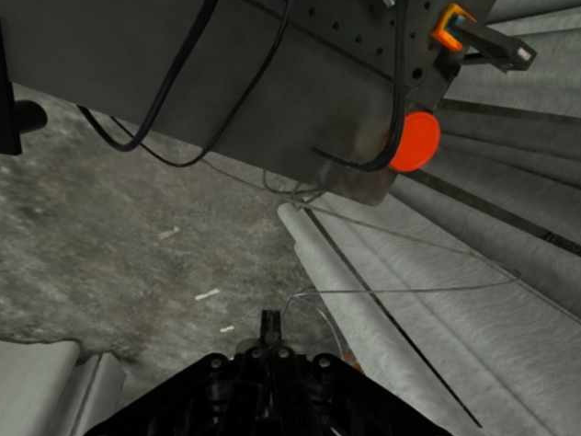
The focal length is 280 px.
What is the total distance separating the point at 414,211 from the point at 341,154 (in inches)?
29.38

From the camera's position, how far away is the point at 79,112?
91.7 centimetres

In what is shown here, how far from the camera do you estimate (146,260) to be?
1.219m

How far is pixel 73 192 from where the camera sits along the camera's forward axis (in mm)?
1017

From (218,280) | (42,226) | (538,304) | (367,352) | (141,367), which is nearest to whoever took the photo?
(538,304)

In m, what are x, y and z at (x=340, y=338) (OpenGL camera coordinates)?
(0.313, -0.775, -1.809)

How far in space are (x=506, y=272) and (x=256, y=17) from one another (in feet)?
2.531

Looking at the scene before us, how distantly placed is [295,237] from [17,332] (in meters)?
1.368

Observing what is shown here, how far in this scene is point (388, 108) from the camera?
31.9 cm

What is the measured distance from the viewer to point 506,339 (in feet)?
1.887

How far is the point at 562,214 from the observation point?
61.9 cm

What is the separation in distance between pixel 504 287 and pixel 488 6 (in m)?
0.623

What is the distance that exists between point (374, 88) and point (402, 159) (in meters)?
0.088

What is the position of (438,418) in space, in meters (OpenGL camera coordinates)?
(0.264, -0.361, -0.520)

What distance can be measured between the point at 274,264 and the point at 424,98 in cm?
117.8

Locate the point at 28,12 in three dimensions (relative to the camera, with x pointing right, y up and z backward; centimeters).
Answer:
(-20.0, 15.7, -19.8)

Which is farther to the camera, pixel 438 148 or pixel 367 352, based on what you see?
pixel 438 148

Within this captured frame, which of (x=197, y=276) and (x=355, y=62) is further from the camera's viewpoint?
(x=197, y=276)

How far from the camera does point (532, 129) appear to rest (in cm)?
73.3

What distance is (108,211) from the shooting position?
1.082 meters

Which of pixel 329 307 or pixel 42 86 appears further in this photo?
pixel 329 307

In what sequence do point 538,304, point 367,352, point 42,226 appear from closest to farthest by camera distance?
1. point 538,304
2. point 367,352
3. point 42,226

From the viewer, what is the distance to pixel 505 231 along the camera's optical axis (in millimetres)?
673
